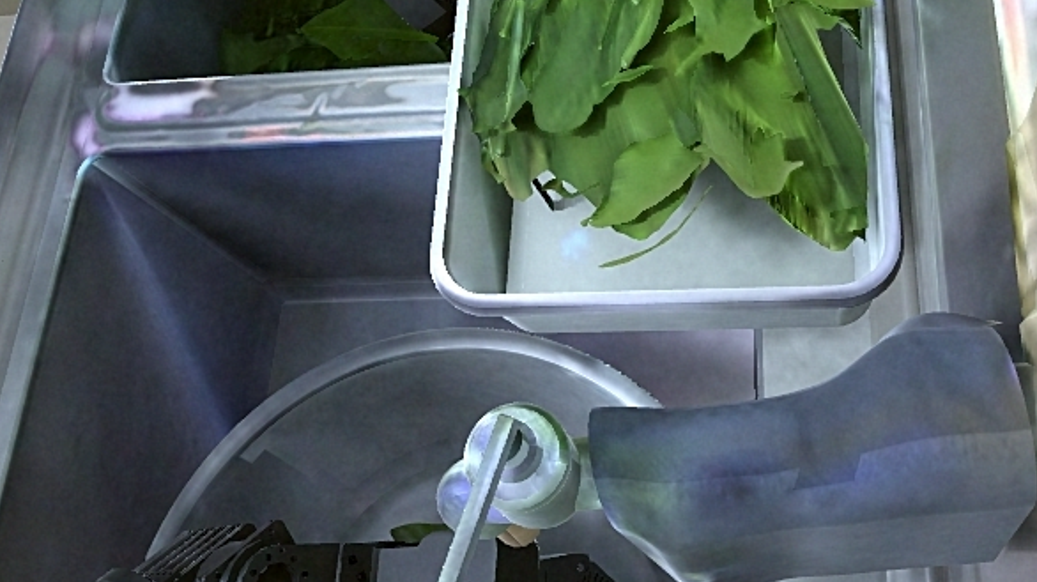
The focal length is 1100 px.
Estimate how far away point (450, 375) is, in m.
0.710
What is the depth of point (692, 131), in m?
0.503
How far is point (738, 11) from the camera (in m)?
0.508
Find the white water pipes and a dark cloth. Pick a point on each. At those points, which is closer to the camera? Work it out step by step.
White water pipes: pixel (1023, 2), depth: about 32.1 cm
Dark cloth: pixel (903, 490), depth: about 28.0 cm
Compare the depths: 28.0 < 32.1
Closer to the camera: dark cloth
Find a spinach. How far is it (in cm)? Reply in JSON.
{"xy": [673, 27], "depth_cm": 50.3}
